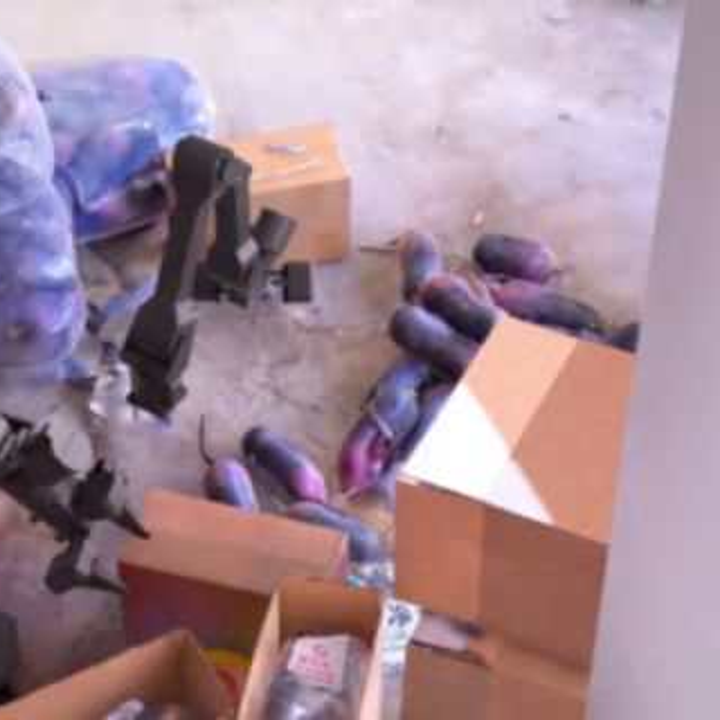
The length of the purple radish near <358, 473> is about 17 cm.
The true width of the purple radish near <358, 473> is 6 cm.
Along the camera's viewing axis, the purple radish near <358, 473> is 346 cm out.
